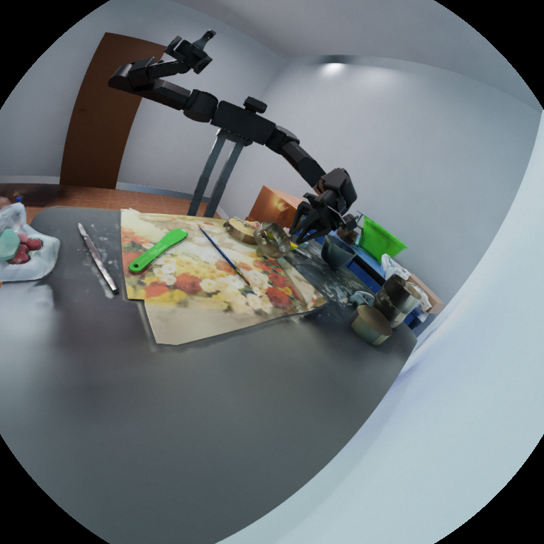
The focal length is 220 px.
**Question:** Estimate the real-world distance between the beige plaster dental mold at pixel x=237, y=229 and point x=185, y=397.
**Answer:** 36.6cm

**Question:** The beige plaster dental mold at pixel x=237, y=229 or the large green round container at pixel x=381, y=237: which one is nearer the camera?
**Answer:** the beige plaster dental mold

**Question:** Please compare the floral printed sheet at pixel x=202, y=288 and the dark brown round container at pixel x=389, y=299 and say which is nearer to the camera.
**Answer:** the floral printed sheet

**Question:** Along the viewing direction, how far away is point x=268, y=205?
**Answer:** 152.5cm

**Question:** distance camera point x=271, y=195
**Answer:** 150.4cm

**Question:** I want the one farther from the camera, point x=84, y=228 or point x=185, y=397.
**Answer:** point x=84, y=228

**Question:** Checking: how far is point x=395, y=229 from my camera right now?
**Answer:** 136.3cm

